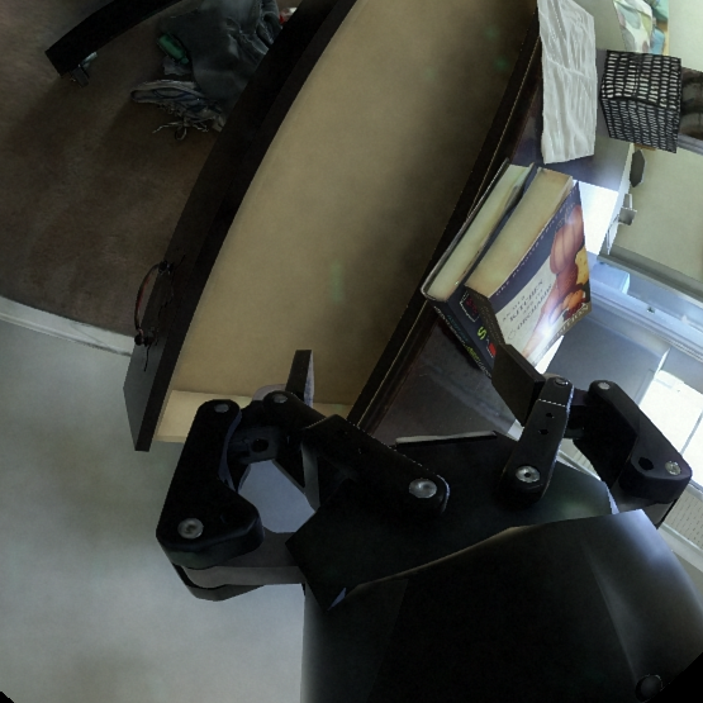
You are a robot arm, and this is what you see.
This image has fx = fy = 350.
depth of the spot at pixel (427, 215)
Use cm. 39.8 cm, roughly.
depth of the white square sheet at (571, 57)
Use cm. 24.3 cm, roughly.
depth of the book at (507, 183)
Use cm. 24.9 cm, roughly.
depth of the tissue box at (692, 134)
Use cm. 25.3 cm, roughly.
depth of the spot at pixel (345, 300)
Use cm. 38.5 cm, roughly.
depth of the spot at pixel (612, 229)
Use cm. 99.5 cm, roughly.
